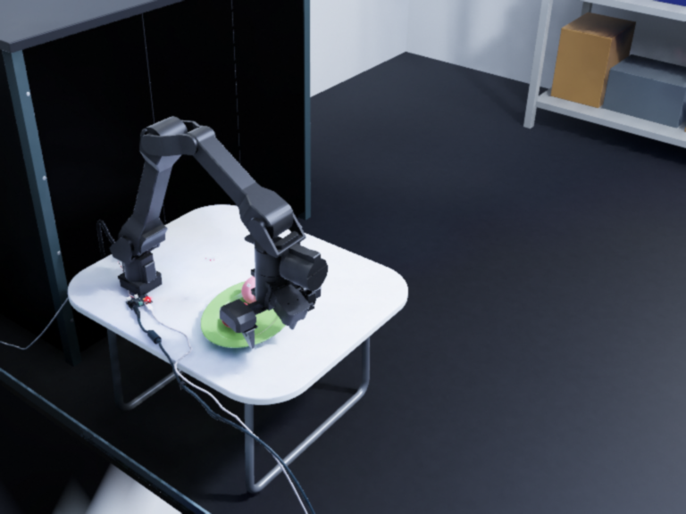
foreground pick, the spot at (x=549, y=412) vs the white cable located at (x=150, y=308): white cable located at (x=150, y=308)
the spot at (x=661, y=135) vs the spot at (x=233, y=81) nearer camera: spot at (x=233, y=81)
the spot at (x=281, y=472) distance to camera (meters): 1.8
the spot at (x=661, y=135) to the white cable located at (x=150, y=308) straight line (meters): 2.0
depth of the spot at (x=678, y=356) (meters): 2.1
